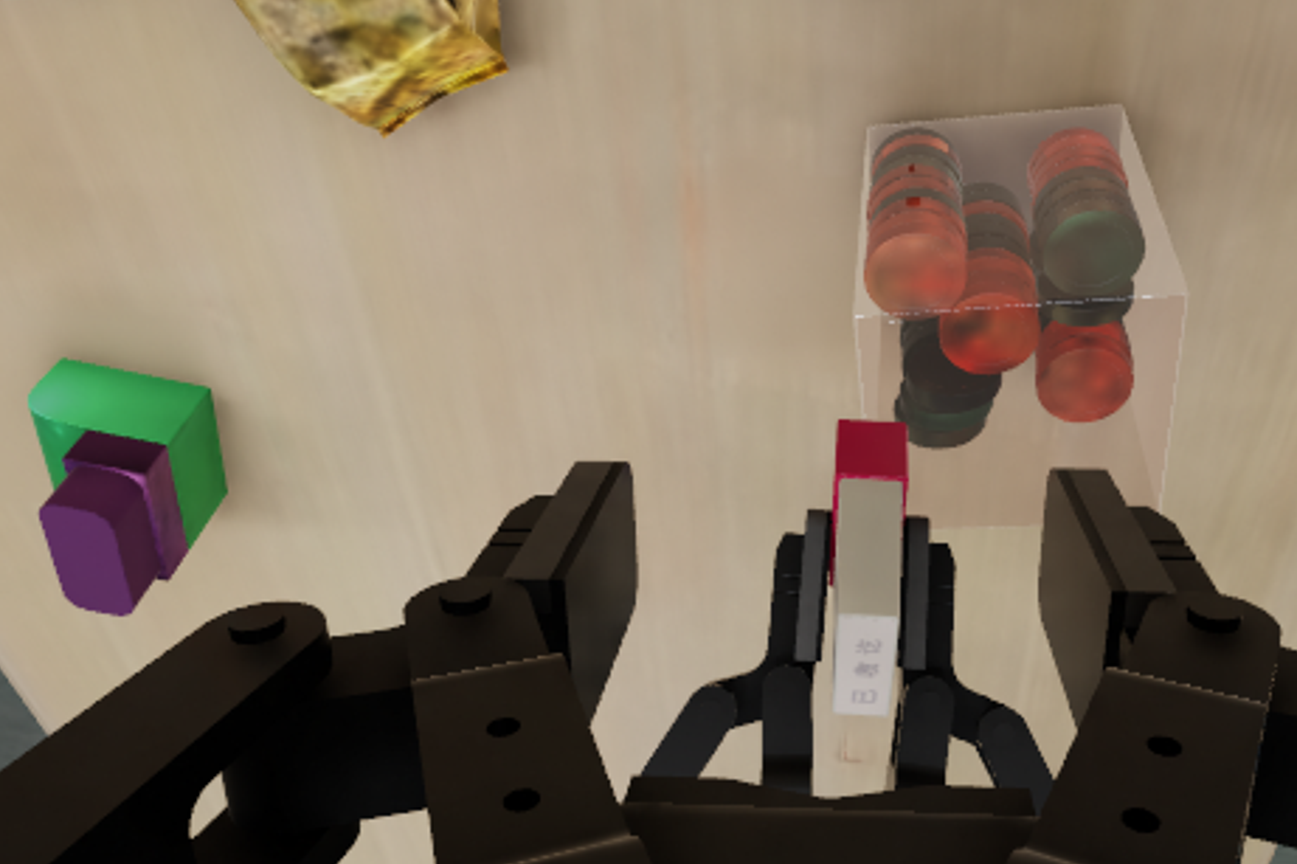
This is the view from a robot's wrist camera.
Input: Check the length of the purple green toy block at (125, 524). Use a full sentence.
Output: Measured along its longest side, the purple green toy block at (125, 524) is about 7.3 centimeters.
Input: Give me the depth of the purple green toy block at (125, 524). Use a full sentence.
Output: From where the picture was taken, the purple green toy block at (125, 524) is about 44.4 centimeters away.
